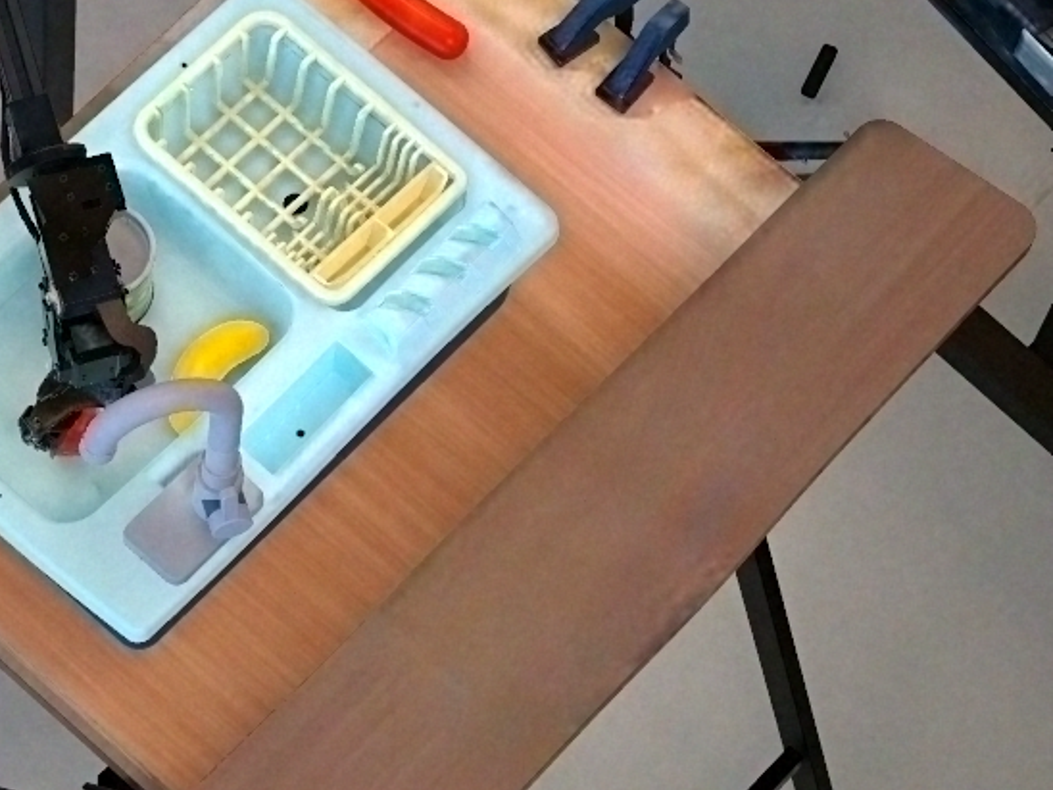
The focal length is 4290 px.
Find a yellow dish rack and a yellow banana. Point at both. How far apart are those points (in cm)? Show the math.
Yellow dish rack: pixel (325, 283), depth ≈ 262.1 cm
Yellow banana: pixel (196, 360), depth ≈ 263.3 cm
Difference in the image plane ≈ 9.2 cm
Depth difference = 263.3 - 262.1 = 1.2 cm
Total distance = √(difference in the image plane² + depth difference²) = √(9.2² + 1.2²) = 9.3 cm
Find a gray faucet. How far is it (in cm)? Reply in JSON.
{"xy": [223, 437], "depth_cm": 244.7}
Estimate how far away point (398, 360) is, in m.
2.61
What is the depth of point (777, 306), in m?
2.63
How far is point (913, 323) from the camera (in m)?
2.63
